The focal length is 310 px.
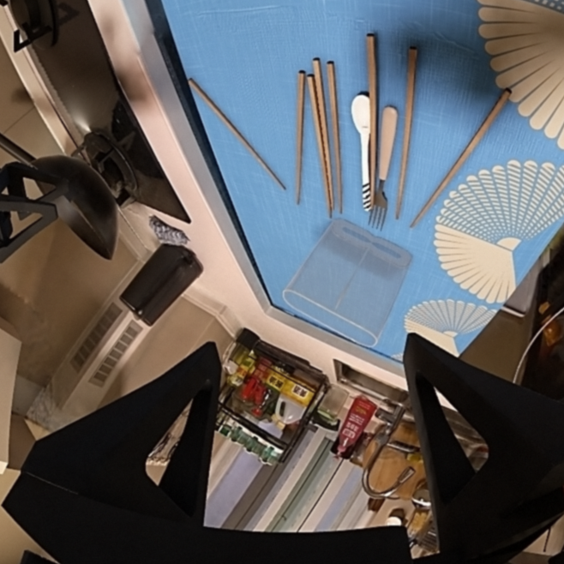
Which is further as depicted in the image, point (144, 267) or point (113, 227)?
point (144, 267)

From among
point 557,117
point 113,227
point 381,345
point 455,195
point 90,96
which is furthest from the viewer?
point 381,345

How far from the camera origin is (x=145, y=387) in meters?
0.075

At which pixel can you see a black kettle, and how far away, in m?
(155, 280), 0.799 m

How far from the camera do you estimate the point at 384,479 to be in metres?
1.044

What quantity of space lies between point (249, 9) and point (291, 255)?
0.477 metres

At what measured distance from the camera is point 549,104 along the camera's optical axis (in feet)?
0.538

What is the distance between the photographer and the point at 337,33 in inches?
9.07

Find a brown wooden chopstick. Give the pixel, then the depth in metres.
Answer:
(409,109), 0.255 metres

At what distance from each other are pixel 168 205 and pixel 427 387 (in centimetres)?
67.1

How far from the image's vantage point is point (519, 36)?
138 millimetres

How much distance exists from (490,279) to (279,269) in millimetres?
477

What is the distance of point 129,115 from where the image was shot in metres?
0.443

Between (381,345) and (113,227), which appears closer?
(113,227)

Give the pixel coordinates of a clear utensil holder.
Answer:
(336,270)

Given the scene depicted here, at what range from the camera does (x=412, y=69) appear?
0.218 metres

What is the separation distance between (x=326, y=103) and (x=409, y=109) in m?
0.100

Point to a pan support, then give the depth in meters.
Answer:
(39,34), 0.305 meters

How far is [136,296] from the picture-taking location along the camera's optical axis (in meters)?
0.779

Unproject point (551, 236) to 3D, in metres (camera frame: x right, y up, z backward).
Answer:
(0.320, 0.050, -0.270)

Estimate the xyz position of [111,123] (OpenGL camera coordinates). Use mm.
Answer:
(-345, 308, -499)
